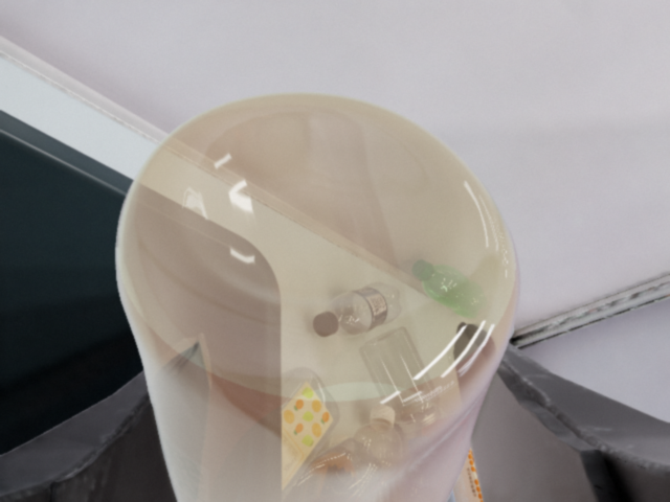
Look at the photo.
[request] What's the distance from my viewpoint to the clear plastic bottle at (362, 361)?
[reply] About 8.5 cm.
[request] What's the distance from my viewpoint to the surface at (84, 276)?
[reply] About 35.5 cm.
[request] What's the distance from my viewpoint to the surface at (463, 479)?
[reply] About 93.5 cm.
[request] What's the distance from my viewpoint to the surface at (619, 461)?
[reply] About 7.4 cm.
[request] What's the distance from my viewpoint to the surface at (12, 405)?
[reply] About 46.1 cm.
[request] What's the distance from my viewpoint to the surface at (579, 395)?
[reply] About 10.0 cm.
